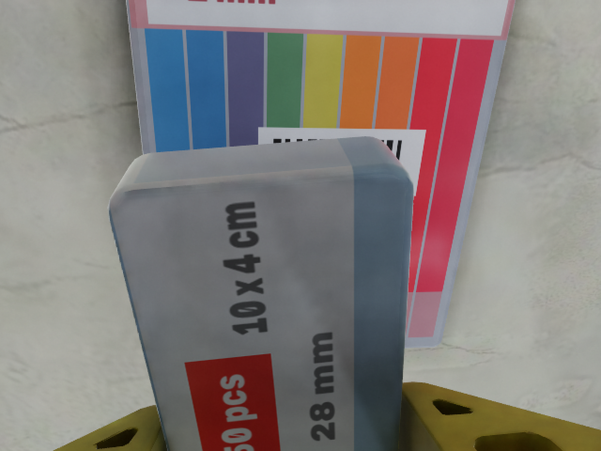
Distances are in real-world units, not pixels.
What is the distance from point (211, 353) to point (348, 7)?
0.093 metres

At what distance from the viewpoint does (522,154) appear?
16.0 centimetres

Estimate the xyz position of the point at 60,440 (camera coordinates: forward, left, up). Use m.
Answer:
(0.201, 0.097, -0.087)

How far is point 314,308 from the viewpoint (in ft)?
0.222

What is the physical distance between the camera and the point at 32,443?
0.657ft

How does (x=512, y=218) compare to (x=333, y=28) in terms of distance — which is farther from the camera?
(x=512, y=218)

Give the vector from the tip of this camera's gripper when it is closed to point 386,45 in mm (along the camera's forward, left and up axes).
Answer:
(35, -25, 82)

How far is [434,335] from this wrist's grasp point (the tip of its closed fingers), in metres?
0.096

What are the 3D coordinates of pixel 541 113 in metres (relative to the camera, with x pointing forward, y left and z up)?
(0.154, -0.075, 0.035)

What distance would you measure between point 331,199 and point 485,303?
146 mm

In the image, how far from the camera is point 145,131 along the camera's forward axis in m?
0.133

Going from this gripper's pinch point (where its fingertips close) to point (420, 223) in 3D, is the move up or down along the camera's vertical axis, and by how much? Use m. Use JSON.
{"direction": "up", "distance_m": 0.036}

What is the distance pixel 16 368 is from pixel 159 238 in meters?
0.158

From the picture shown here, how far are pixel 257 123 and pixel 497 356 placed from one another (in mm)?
138

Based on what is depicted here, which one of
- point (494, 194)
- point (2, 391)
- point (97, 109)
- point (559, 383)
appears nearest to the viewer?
point (97, 109)

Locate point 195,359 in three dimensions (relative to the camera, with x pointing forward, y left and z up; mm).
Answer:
(70, 15, -19)

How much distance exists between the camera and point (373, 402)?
0.253 feet

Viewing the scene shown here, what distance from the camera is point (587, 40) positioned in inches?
5.72

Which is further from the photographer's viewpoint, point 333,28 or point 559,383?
point 559,383

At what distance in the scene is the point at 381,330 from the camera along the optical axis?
7.1 centimetres

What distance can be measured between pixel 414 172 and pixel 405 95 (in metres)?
0.023

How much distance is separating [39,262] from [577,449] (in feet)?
0.517

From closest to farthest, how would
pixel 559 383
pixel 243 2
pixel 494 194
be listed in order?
pixel 243 2, pixel 494 194, pixel 559 383

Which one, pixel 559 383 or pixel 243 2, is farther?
pixel 559 383

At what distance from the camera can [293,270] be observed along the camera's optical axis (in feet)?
0.212

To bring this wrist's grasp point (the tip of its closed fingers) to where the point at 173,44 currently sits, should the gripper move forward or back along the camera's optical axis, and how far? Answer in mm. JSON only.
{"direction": "forward", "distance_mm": 31}

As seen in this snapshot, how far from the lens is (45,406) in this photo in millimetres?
192
